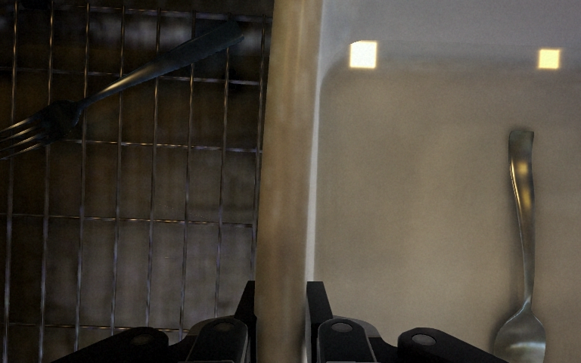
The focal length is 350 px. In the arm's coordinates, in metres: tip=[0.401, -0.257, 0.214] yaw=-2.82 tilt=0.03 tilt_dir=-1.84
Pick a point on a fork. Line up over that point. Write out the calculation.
Fork: at (57, 126)
Where the gripper would land: (284, 231)
Offset right in the picture ≈ -0.173 m
Offset up in the picture ≈ 0.086 m
Picture right, in the arm's axes = (cos(yaw), sin(yaw)) = (cos(-2.82), sin(-2.82)) = (-0.949, -0.316)
Picture up, in the arm's axes = (-sin(yaw), cos(yaw)) = (0.316, -0.949)
Move = offset right × picture right + offset up × picture up = -0.173 × (-0.949, -0.316) + 0.086 × (0.316, -0.949) = (0.191, -0.027) m
Goal = tip + move = (0.401, -0.257) + (0.191, -0.027) = (0.592, -0.284) m
Distance to move = √(0.191² + (-0.027)²) = 0.193 m
Lined up already (within 0.02 m)? 0.193 ≥ 0.02, so no
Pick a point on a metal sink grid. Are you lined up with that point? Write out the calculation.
Metal sink grid: at (228, 76)
Where the gripper would land: (284, 231)
Offset right in the picture ≈ -0.043 m
Offset up in the picture ≈ 0.126 m
Picture right, in the arm's axes = (cos(yaw), sin(yaw)) = (cos(-2.82), sin(-2.82)) = (-0.949, -0.316)
Picture up, in the arm's axes = (-sin(yaw), cos(yaw)) = (0.316, -0.949)
Move = offset right × picture right + offset up × picture up = -0.043 × (-0.949, -0.316) + 0.126 × (0.316, -0.949) = (0.081, -0.106) m
Goal = tip + move = (0.401, -0.257) + (0.081, -0.106) = (0.482, -0.363) m
Distance to move = √(0.081² + (-0.106)²) = 0.133 m
Lined up (within 0.02 m)? 0.133 ≥ 0.02, so no
